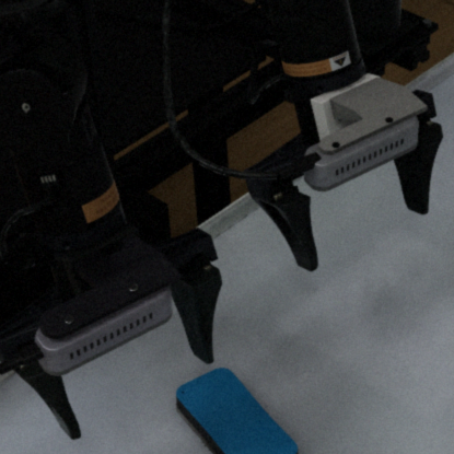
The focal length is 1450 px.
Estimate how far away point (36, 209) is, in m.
0.900
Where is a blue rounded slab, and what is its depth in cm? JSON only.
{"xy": [245, 440], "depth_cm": 107.1}
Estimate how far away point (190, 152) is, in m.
0.985
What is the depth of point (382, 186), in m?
1.318
